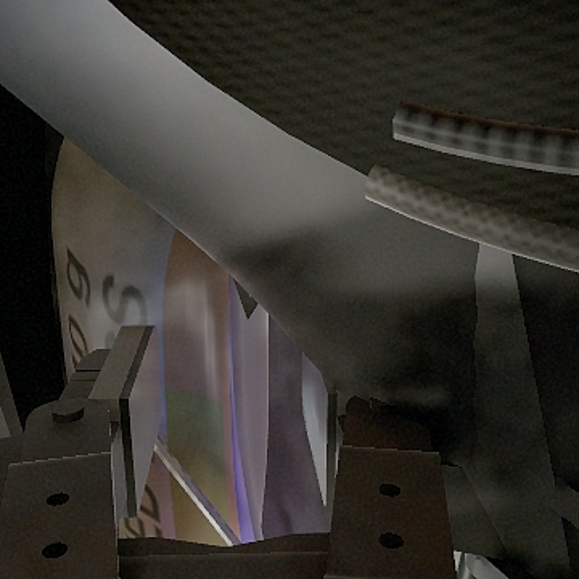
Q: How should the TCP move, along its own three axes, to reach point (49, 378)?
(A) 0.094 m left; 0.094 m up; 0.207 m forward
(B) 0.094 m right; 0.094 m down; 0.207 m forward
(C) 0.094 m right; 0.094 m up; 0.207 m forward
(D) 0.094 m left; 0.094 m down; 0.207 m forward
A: (D)
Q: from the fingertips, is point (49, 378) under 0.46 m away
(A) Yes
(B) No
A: (A)
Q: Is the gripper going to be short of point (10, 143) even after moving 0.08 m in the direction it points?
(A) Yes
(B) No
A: (A)
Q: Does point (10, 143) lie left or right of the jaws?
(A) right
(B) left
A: (B)
